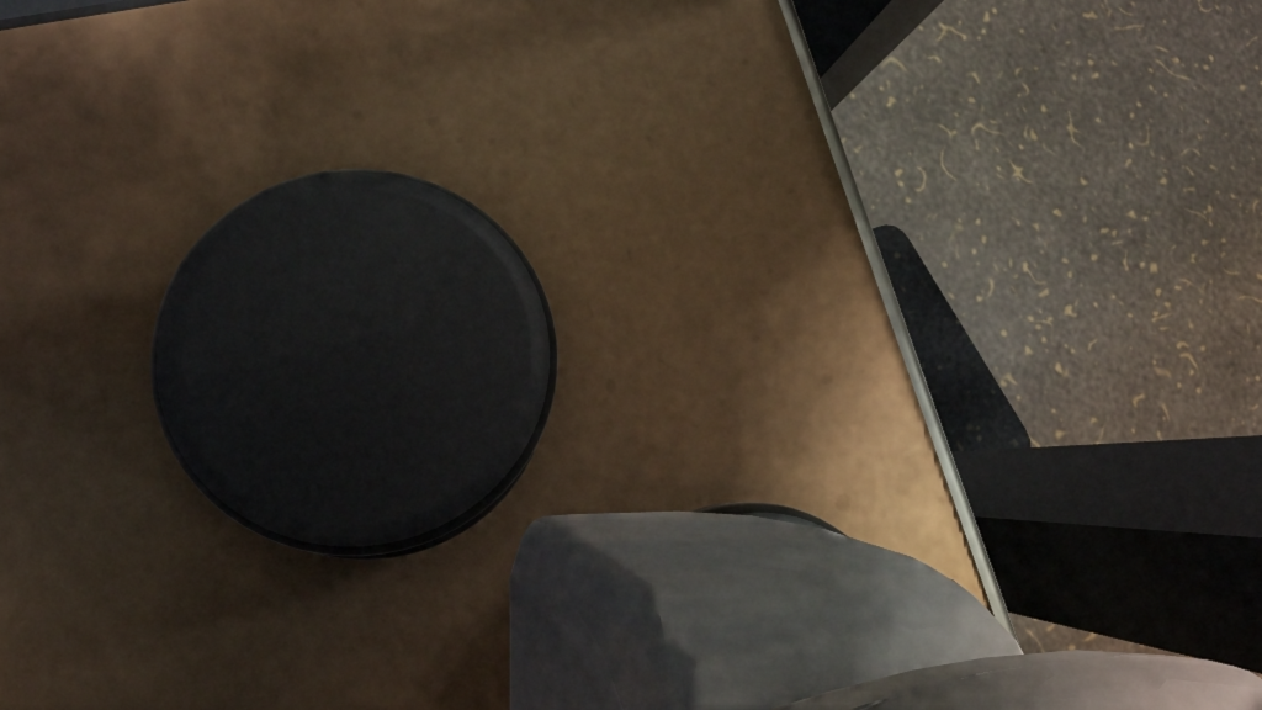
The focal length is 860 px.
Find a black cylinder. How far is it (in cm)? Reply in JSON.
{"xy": [365, 375], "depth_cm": 16.8}
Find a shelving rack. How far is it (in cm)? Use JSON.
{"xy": [928, 402], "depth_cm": 23.5}
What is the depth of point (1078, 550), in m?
0.822
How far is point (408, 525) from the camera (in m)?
0.166
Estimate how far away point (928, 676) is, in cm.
7.7
